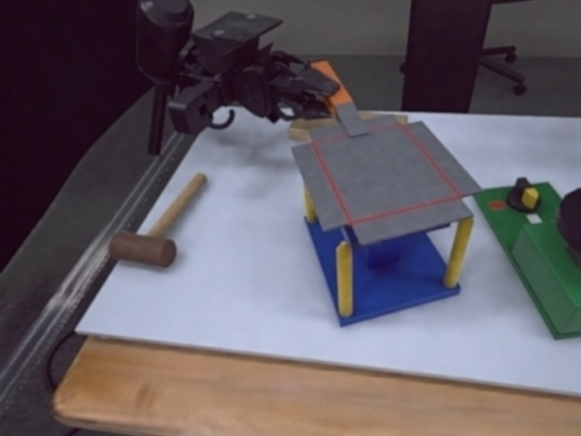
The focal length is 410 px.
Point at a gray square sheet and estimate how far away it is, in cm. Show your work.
Pixel: (395, 178)
Edge pixels: (309, 194), (454, 157)
Size in the image = √((454 - 309)² + (194 - 157)²) = 150 px
Physical size ≈ 15.9 cm
Distance = focal length × physical size / size in the image = 410 × 15.9 / 150 = 43.5 cm
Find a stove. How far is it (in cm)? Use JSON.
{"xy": [557, 267], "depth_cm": 41.4}
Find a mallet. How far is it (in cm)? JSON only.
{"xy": [143, 251], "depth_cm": 50.0}
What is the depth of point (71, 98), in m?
1.694
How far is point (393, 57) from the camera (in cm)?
236.2
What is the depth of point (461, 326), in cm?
44.0
